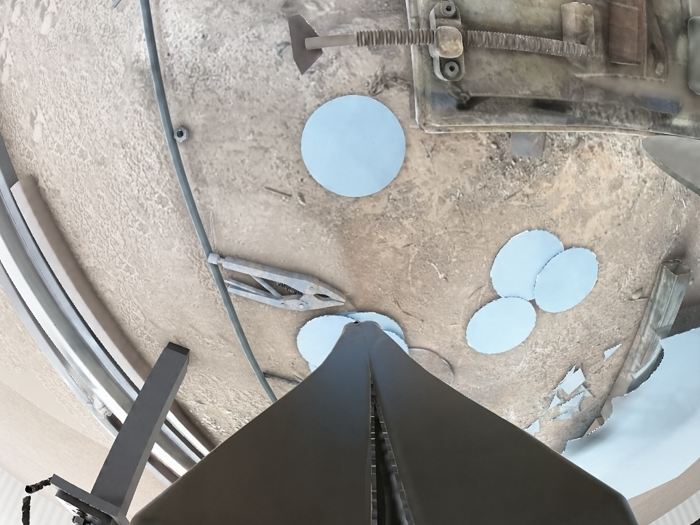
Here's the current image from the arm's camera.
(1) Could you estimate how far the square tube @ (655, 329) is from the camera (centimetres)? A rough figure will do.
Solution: About 46 cm
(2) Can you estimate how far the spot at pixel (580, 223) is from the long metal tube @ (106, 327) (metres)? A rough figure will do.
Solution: About 0.77 m
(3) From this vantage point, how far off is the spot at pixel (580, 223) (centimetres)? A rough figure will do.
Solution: About 41 cm
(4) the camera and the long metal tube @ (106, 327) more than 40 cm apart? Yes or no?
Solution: Yes
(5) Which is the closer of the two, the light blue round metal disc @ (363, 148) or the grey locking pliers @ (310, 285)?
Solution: The light blue round metal disc
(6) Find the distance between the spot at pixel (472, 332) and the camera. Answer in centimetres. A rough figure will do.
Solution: About 51 cm
